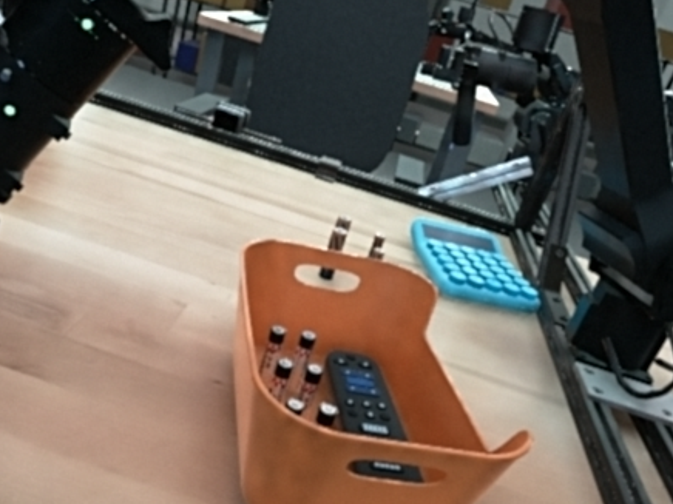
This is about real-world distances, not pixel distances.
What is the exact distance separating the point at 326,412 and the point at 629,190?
28.9 centimetres

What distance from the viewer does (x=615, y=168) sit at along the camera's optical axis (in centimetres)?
49.9

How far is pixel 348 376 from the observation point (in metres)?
0.43

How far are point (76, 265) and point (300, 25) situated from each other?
1572mm

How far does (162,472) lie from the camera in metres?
0.34

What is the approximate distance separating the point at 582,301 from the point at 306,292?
26.1cm

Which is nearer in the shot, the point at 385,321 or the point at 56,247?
the point at 385,321

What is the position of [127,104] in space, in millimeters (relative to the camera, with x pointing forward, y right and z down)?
(933, -298, -210)

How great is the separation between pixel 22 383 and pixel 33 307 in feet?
0.28

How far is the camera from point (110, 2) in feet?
1.09

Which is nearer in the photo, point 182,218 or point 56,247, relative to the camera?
point 56,247

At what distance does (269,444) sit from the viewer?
11.70 inches

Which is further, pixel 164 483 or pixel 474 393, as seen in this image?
pixel 474 393

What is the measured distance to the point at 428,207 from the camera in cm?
93.1

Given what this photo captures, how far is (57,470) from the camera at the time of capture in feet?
1.03

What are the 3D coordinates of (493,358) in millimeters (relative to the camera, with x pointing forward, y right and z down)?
(577, 134, 92)

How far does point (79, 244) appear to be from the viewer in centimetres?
54.0
